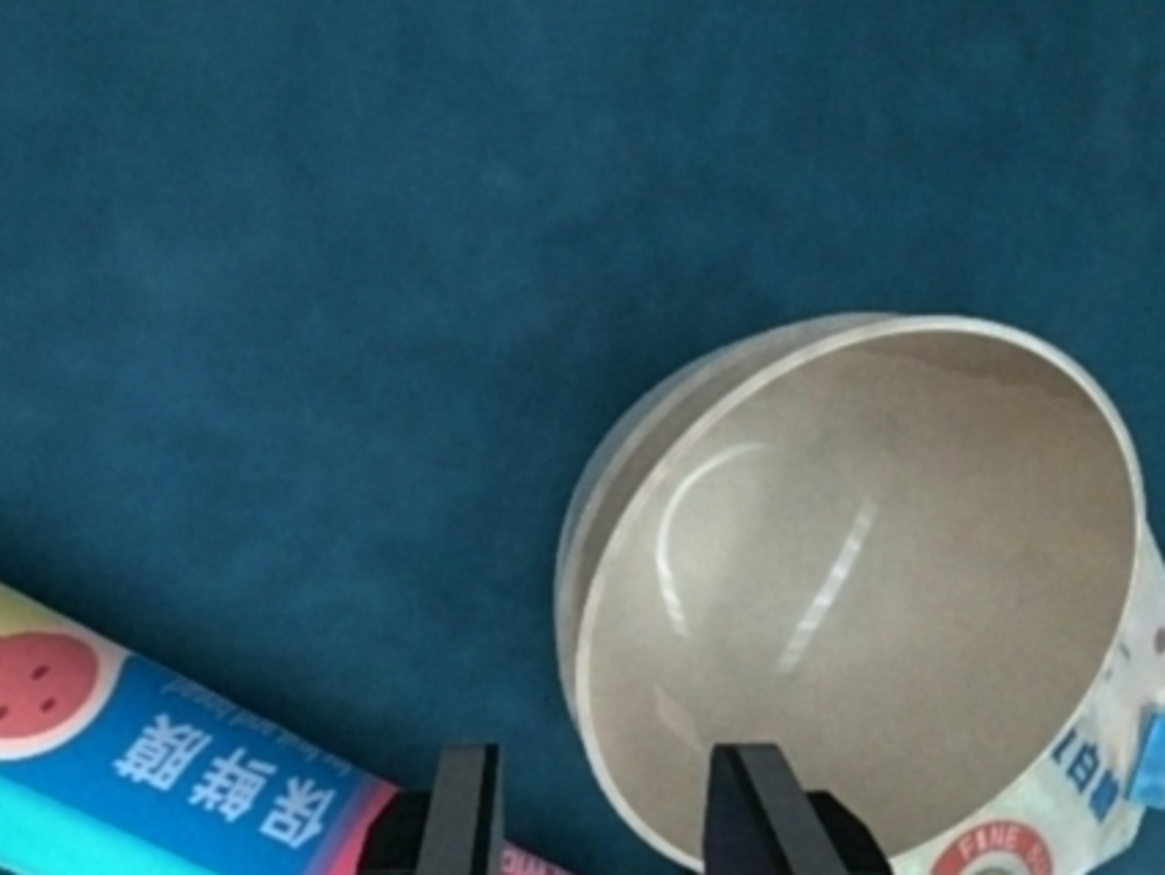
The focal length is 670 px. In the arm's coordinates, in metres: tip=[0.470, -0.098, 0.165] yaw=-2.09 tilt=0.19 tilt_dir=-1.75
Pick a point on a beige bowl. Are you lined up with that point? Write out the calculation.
Beige bowl: pixel (873, 478)
Going straight down, the gripper lands at: (491, 531)
Offset right in the image ≈ 0.098 m
Offset up in the image ≈ 0.017 m
Image right, in the arm's axes = (cos(yaw), sin(yaw)) = (cos(-2.09), sin(-2.09)) = (-0.496, -0.868)
Image up, in the arm's axes = (-sin(yaw), cos(yaw)) = (0.868, -0.496)
Move = offset right × image right + offset up × image up = 0.098 × (-0.496, -0.868) + 0.017 × (0.868, -0.496) = (-0.034, -0.093) m
New position = tip + move = (0.470, -0.098) + (-0.034, -0.093) = (0.436, -0.191) m
Length of the move = √((-0.034)² + (-0.093)²) = 0.099 m
Lined up (within 0.02 m)? 0.099 ≥ 0.02, so no
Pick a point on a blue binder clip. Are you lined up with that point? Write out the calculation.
Blue binder clip: pixel (1158, 761)
Going straight down, the gripper lands at: (491, 531)
Offset right in the image ≈ 0.223 m
Offset up in the image ≈ -0.089 m
Image right, in the arm's axes = (cos(yaw), sin(yaw)) = (cos(-2.09), sin(-2.09)) = (-0.496, -0.868)
Image up, in the arm's axes = (-sin(yaw), cos(yaw)) = (0.868, -0.496)
Move = offset right × image right + offset up × image up = 0.223 × (-0.496, -0.868) + (-0.089) × (0.868, -0.496) = (-0.188, -0.149) m
New position = tip + move = (0.470, -0.098) + (-0.188, -0.149) = (0.282, -0.247) m
Length of the move = √((-0.188)² + (-0.149)²) = 0.240 m
Lined up (within 0.02 m)? 0.240 ≥ 0.02, so no
